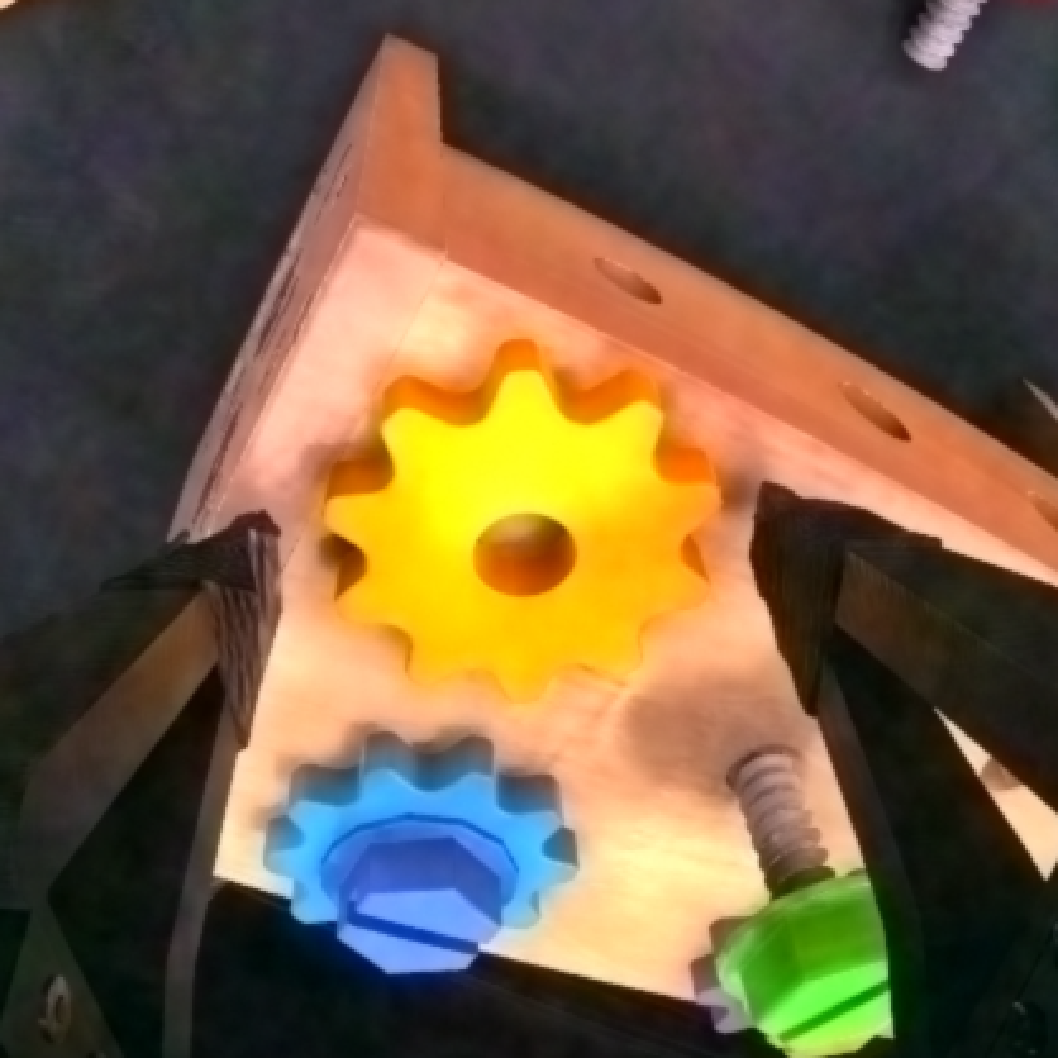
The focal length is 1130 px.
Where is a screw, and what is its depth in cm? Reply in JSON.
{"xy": [406, 904], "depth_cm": 17.3}
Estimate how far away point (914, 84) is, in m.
0.23
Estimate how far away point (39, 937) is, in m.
0.07
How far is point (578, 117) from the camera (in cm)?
24.2
